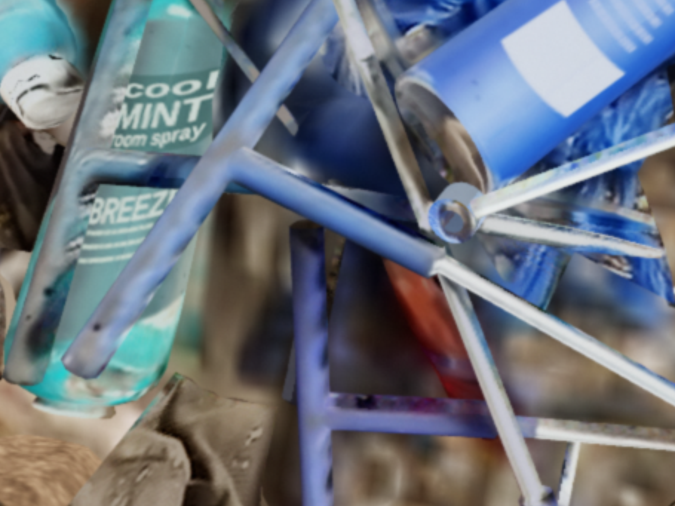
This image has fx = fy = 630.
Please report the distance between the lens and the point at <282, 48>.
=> ~26.4 cm
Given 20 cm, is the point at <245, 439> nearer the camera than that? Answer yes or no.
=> no
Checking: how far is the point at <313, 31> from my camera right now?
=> ~26.6 cm
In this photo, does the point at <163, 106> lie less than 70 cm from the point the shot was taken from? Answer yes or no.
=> yes
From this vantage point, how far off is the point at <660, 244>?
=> ~25.4 cm
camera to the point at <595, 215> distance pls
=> ~26.2 cm
